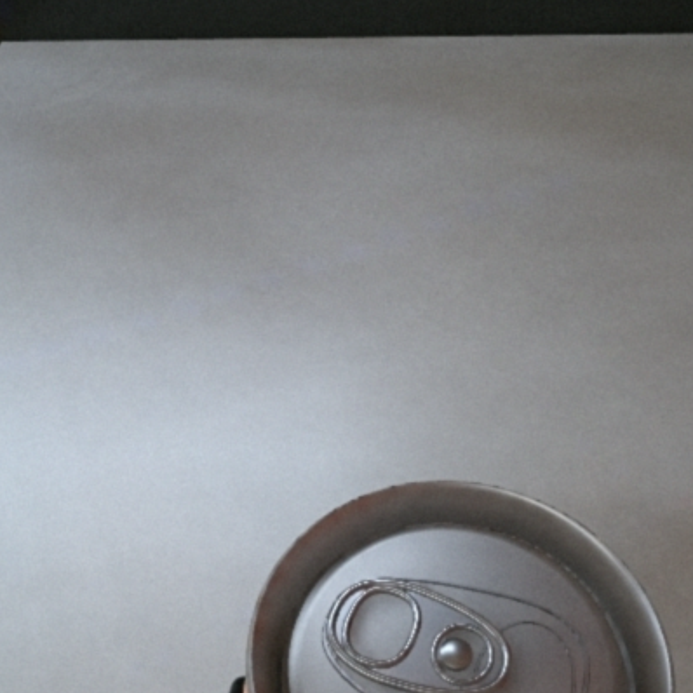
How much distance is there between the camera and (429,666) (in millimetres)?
105

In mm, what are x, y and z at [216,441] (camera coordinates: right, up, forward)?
(-41, -30, 268)

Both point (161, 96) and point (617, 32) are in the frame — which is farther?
point (617, 32)

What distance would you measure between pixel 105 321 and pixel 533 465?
0.527ft

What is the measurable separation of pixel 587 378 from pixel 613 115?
182 mm

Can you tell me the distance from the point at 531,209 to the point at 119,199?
174 millimetres

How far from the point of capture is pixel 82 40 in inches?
19.42

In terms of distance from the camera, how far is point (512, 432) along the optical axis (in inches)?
10.51

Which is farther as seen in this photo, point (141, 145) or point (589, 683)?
point (141, 145)

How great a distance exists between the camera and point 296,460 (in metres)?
0.261

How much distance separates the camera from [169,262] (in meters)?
0.337

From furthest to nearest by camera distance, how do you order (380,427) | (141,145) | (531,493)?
(141,145) > (380,427) > (531,493)

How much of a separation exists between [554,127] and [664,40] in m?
0.117

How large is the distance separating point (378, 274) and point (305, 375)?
6.0 centimetres

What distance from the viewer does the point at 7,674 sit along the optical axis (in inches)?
8.36

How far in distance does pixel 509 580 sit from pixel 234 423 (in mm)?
168

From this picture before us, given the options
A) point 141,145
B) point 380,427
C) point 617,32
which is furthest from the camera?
point 617,32

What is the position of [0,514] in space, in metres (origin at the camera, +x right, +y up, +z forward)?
(-0.101, -0.049, 0.249)

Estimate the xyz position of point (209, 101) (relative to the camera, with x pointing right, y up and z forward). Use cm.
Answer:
(-6.7, 12.0, 43.3)

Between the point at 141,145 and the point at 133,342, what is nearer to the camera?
the point at 133,342

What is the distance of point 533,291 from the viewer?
0.318 meters

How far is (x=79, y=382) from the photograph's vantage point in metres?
0.289

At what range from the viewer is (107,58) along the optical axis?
1.550 ft
